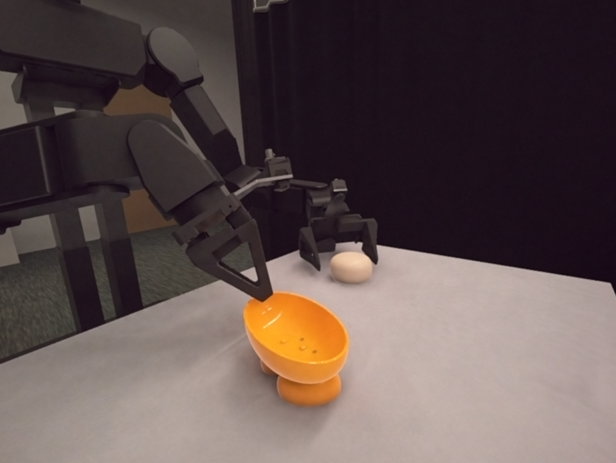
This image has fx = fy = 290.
Given pixel (168, 122) and pixel (438, 88), return the one farther from the camera. Format: JSON
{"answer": "pixel (438, 88)"}

Does pixel (610, 245) lie farther from the camera than pixel (168, 209)? Format: JSON
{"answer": true}

Which is nearest the camera out of pixel (443, 234) and the orange bowl at (302, 348)? Format: JSON
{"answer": "orange bowl at (302, 348)"}

How far are pixel (71, 65) and the orange bowl at (302, 348) from each other? Report lengths in centimeters. Format: JSON
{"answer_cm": 66.8}

